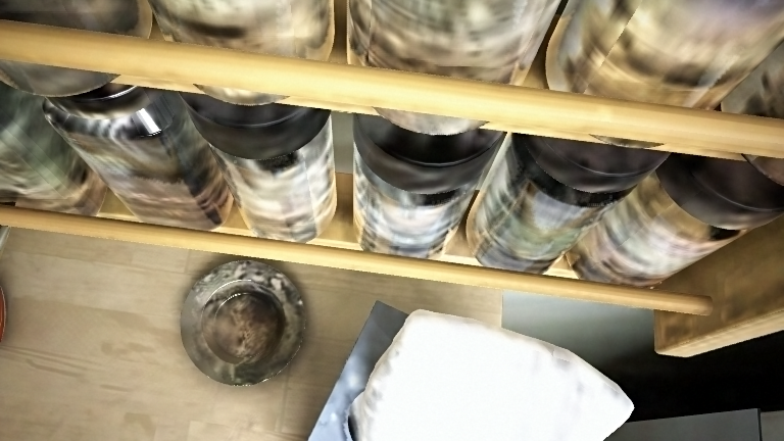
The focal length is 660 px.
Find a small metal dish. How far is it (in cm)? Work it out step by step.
Position in the image: (240, 311)
Edge pixels: (180, 323), (305, 323)
Size in pixels = 305 − 180 = 125 px
Actual size ≈ 8.6 cm
Depth = focal length × actual size ÷ size in pixels = 660 × 8.6 ÷ 125 = 45.4 cm
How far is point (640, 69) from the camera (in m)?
0.141
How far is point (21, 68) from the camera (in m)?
0.152
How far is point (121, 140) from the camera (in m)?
0.205
